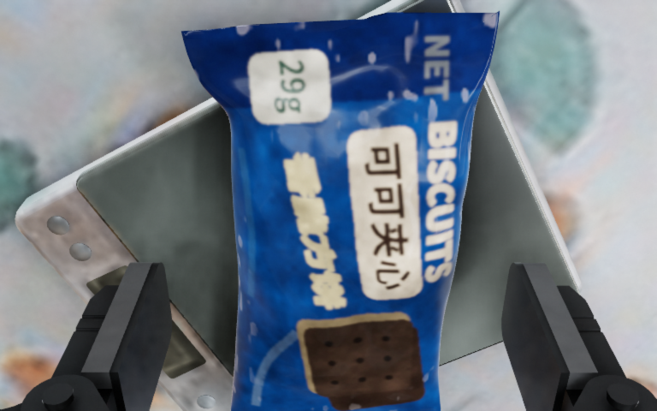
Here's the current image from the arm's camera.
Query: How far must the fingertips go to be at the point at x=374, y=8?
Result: It measures 6.5 centimeters.
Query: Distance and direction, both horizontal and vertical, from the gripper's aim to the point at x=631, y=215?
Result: Shift 8.2 centimeters right and 0.1 centimeters up.
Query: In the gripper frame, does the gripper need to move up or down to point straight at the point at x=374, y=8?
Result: It's up in the gripper's frame.
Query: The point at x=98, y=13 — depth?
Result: Around 16.1 centimeters.
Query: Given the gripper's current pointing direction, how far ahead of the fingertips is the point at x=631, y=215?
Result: Approx. 3.1 centimeters.
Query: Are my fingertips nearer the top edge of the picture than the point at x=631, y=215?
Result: No.
